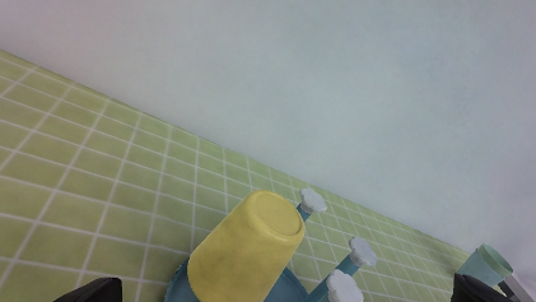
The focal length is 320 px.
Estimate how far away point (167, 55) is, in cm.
47.0
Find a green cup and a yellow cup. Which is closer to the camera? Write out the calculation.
Green cup: pixel (490, 259), depth: about 65.9 cm
Yellow cup: pixel (238, 286), depth: about 24.0 cm
Depths: 24.0 < 65.9
Closer: yellow cup
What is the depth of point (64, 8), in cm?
41.4
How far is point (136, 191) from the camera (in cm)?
36.8
